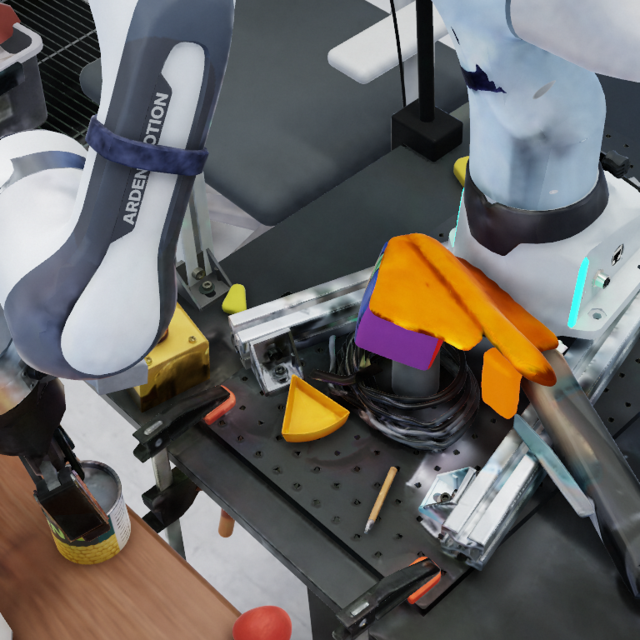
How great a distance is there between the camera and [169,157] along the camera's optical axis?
69.4cm

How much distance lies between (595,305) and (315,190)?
694 millimetres

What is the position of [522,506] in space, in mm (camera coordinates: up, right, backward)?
(-160, 174, -1083)

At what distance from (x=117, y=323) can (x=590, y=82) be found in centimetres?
49.0

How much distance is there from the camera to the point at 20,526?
1.061m

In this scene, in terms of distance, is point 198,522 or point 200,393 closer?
point 200,393

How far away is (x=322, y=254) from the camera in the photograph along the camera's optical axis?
133.7 centimetres

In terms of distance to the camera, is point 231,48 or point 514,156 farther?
point 231,48

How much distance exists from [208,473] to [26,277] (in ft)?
1.499

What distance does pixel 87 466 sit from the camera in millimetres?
1035

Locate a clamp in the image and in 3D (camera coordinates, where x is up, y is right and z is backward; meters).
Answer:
[179,416], at (-0.087, -0.126, -1.136)

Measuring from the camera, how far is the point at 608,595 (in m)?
1.045

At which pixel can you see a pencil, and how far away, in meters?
[377, 509], 1.090 meters

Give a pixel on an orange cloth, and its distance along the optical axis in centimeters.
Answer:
[476, 310], 107.1 centimeters

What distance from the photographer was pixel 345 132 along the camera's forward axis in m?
1.827

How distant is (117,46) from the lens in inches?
26.46

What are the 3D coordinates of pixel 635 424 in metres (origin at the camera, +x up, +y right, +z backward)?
(-0.097, 0.292, -1.166)

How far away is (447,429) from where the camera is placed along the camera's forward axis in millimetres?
1123

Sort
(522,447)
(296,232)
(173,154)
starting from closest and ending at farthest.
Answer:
1. (173,154)
2. (522,447)
3. (296,232)

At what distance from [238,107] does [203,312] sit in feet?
2.195

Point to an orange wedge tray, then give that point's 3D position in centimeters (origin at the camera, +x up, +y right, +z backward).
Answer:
(312, 412), at (-8.6, -0.7, -116.6)
